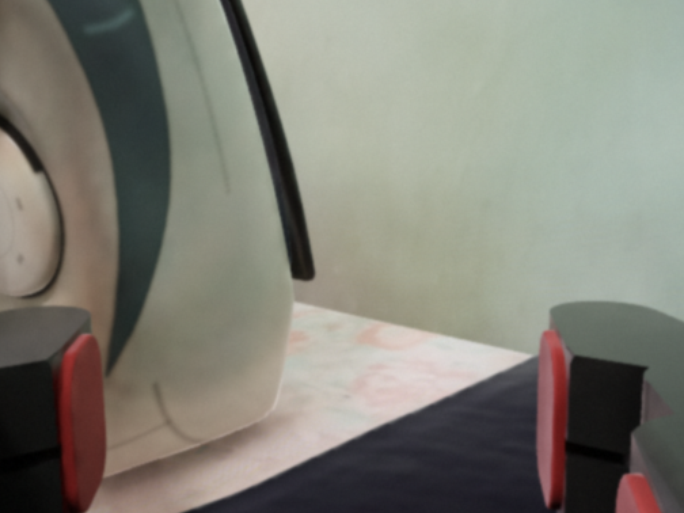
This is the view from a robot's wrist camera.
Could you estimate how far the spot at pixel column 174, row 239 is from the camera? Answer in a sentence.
The distance from the camera to the spot at pixel column 174, row 239 is 252 mm.

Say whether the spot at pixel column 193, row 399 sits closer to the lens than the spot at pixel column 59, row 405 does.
No.

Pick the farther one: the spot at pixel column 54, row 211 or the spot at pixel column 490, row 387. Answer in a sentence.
Between the spot at pixel column 490, row 387 and the spot at pixel column 54, row 211, the one that lies farther from the camera is the spot at pixel column 490, row 387.

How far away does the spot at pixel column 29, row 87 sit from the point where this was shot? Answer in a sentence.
Seen from the camera, the spot at pixel column 29, row 87 lies at a depth of 225 mm.

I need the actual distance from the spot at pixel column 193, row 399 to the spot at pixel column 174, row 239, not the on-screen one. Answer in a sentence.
The segment joining the spot at pixel column 193, row 399 and the spot at pixel column 174, row 239 has a length of 54 mm.

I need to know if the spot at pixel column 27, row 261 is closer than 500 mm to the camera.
Yes.

